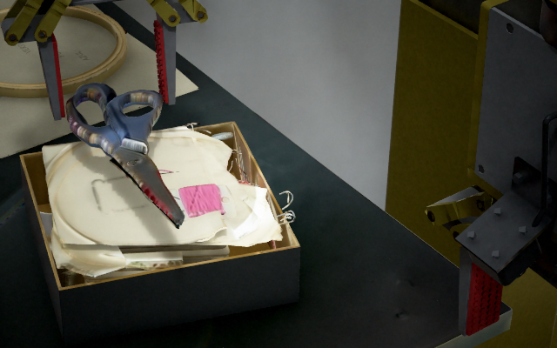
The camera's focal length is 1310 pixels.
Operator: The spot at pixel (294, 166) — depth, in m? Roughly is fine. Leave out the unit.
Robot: 1.02
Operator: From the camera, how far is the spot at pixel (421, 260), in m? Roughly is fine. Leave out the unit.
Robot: 0.93
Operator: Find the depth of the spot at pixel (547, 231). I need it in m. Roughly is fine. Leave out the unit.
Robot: 0.57
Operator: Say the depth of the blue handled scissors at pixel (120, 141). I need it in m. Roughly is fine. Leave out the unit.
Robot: 0.88
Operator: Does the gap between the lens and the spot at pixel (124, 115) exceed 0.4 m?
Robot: yes
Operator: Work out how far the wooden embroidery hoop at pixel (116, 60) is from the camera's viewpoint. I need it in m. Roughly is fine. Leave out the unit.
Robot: 1.13
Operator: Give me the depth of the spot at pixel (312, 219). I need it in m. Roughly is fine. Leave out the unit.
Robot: 0.97
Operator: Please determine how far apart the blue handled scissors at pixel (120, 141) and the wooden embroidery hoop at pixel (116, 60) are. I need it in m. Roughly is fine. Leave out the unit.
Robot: 0.27
